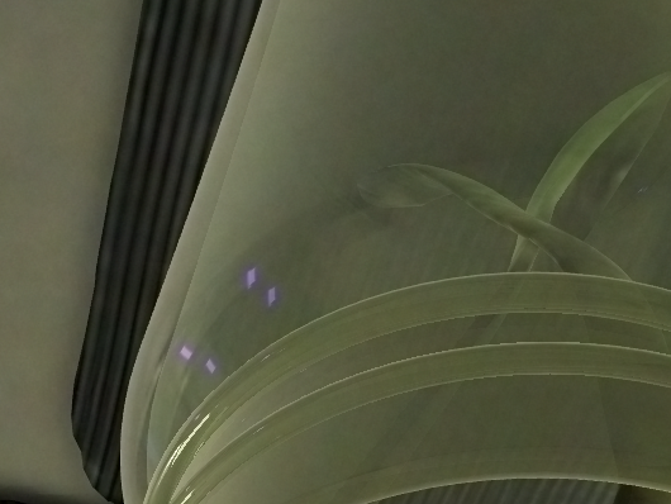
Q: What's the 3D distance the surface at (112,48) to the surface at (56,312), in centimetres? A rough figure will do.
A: Somewhere around 6 centimetres.
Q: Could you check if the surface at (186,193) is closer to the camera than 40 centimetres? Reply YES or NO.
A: YES
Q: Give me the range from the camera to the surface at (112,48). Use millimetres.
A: Somewhere near 213 millimetres.
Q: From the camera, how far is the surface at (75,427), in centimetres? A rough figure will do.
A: Estimated at 26 centimetres.
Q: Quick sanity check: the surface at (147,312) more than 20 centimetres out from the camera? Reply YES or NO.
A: YES
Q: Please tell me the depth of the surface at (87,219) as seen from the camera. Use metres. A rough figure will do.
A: About 0.23 metres from the camera.
